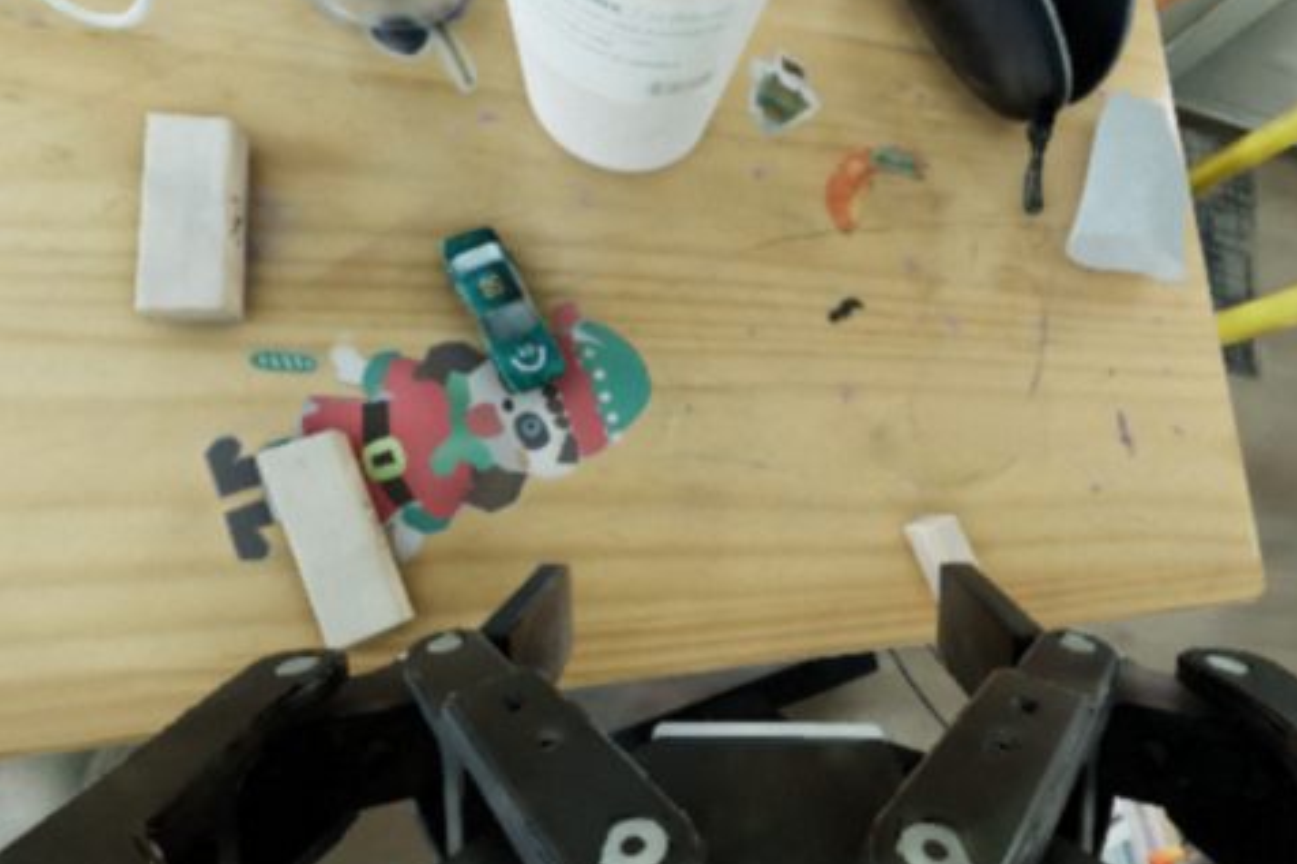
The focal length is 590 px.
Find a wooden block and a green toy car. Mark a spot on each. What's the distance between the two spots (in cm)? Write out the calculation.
Wooden block: pixel (189, 170), depth ~ 21.8 cm
Green toy car: pixel (502, 331), depth ~ 23.7 cm
Difference across the image ~ 12.2 cm
Depth difference = 23.7 - 21.8 = 1.9 cm
Total distance = sqrt(difference across the image**2 + depth difference**2) = sqrt(12.2**2 + 1.9**2) = 12.3 cm
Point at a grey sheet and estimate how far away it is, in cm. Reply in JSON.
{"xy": [1143, 222], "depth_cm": 33.2}
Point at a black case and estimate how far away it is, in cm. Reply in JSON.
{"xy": [974, 4], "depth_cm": 29.8}
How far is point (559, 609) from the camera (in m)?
0.127
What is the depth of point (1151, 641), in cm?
145.2
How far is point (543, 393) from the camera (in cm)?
25.3
